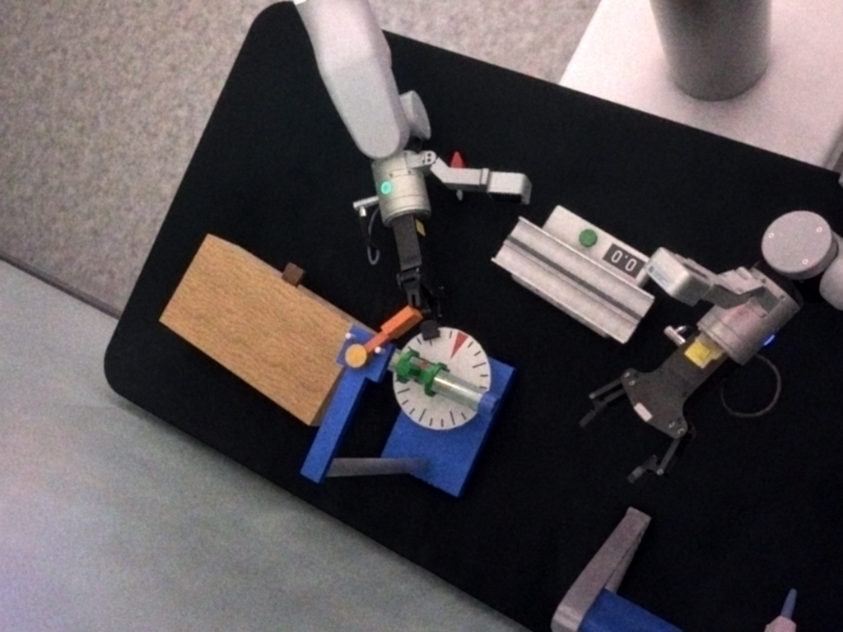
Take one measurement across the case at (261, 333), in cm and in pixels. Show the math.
Actual size ≈ 15.1 cm
Endpoints: (234, 372), (305, 271)
Size in pixels = √((305 − 234)² + (372 − 271)²) = 123 px
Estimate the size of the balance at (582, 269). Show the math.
Actual size ≈ 18.0 cm
Endpoints: (515, 226), (647, 311)
Size in pixels = √((647 − 515)² + (311 − 226)²) = 157 px
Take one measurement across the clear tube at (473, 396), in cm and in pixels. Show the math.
Actual size ≈ 7.0 cm
Endpoints: (434, 378), (497, 408)
Size in pixels = √((497 − 434)² + (408 − 378)²) = 70 px
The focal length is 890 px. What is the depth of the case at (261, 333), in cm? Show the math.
Depth = focal length × actual size / size in pixels = 890 × 15.1 / 123 = 109.3 cm
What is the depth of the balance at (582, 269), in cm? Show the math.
Depth = focal length × actual size / size in pixels = 890 × 18.0 / 157 = 102.0 cm
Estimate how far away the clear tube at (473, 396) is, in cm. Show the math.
Depth = focal length × actual size / size in pixels = 890 × 7.0 / 70 = 89.0 cm
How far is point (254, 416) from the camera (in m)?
1.153
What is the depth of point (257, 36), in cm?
124.1
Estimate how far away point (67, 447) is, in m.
0.953
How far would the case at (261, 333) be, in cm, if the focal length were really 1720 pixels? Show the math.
Depth = focal length × actual size / size in pixels = 1720 × 15.1 / 123 = 211.2 cm
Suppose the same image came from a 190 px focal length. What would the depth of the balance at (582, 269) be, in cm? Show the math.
Depth = focal length × actual size / size in pixels = 190 × 18.0 / 157 = 21.8 cm
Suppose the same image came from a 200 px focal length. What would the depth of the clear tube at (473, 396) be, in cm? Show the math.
Depth = focal length × actual size / size in pixels = 200 × 7.0 / 70 = 20.0 cm
